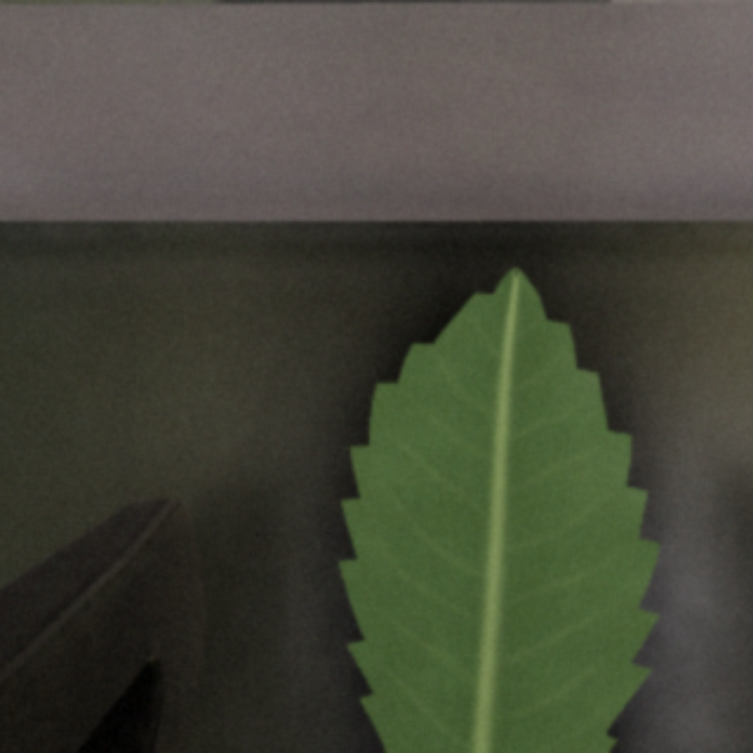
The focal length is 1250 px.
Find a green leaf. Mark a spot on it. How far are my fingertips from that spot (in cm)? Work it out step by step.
Where the fingertips would meet: at (499, 544), depth ≈ 11.3 cm
Green leaf: at (549, 556), depth ≈ 15.0 cm
Ahead = object depth - fingertip depth = 15.0 - 11.3 = 3.7 cm
Right of the fingertips ≈ 0.5 cm
Down from the fingertips ≈ 0.6 cm
Total distance = sqrt(ahead^2 + right^2 + down^2) = sqrt(3.7^2 + 0.5^2 + 0.6^2) = 3.8 cm
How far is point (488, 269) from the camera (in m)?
0.159
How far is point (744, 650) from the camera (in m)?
0.152
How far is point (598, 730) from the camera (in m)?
0.142
